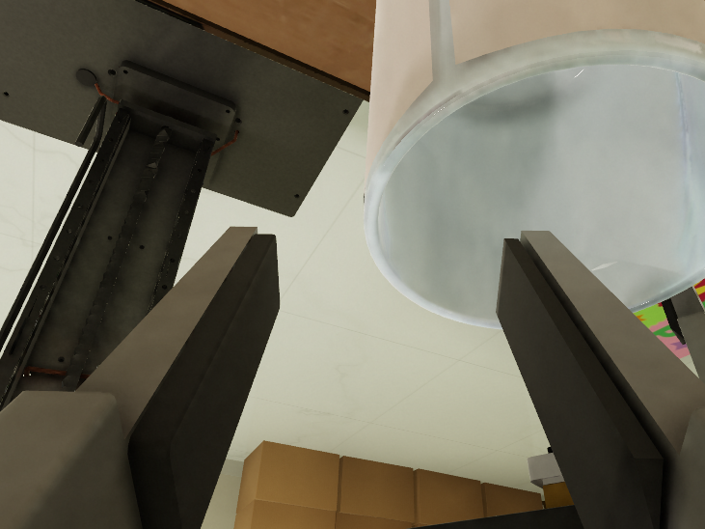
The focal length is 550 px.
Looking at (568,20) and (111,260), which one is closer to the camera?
(568,20)

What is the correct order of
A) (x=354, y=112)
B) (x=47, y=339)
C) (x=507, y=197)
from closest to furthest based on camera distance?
1. (x=507, y=197)
2. (x=47, y=339)
3. (x=354, y=112)

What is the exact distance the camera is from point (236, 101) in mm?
829

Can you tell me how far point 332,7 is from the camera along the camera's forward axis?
37.1cm

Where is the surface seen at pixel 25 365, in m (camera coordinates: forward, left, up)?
(0.582, 0.344, -0.106)

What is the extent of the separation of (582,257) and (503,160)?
47 millimetres

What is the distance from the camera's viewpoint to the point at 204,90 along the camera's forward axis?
815mm

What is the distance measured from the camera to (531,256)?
0.074 metres

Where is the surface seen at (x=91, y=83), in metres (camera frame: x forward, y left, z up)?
(0.810, 0.385, 0.266)

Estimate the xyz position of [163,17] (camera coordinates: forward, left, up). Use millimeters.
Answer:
(726, 250, 326)

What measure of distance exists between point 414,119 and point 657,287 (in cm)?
8.0

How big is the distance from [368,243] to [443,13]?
0.163ft

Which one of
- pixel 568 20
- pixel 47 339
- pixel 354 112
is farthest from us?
pixel 354 112

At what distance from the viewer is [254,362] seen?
0.067 m

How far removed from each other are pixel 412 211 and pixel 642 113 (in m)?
0.071

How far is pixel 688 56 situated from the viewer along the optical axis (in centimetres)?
8.4

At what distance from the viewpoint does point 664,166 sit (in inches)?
5.60

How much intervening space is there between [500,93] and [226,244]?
0.149 metres

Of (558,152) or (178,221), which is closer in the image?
(558,152)

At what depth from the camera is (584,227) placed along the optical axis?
0.158 meters

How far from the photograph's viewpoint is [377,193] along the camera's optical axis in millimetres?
111

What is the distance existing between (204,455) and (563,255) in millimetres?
50

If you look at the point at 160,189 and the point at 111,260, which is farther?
the point at 160,189
